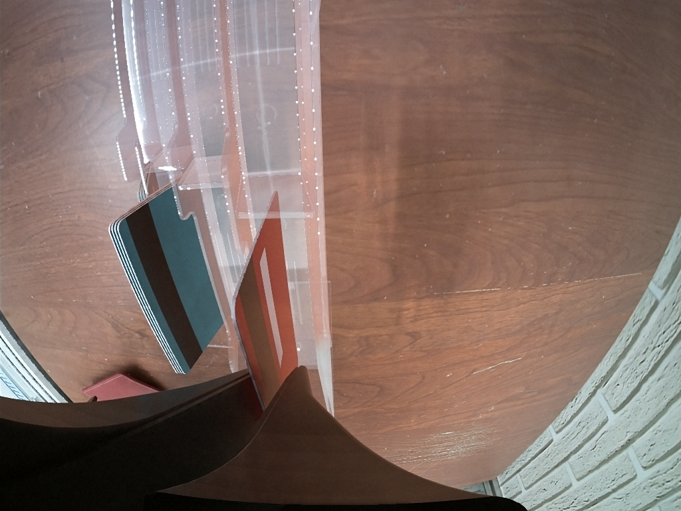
[request] Where along the depth axis is the red credit card @ (x=274, y=339), counting from the camera (m)?
[reply] 0.094 meters
[request] Is the teal credit card @ (x=112, y=230) nearer to the point the photo was taken from than the point at (x=608, y=437)?
[reply] Yes
[request] How far away from the viewer does the point at (x=550, y=457) sit (m)?
[reply] 0.413 meters
[request] The point at (x=118, y=96) and the red credit card @ (x=274, y=339): distance (m)?
[reply] 0.154 meters
[request] Which object, the point at (x=525, y=378) or the point at (x=118, y=96), has more distance to the camera?
[reply] The point at (x=525, y=378)
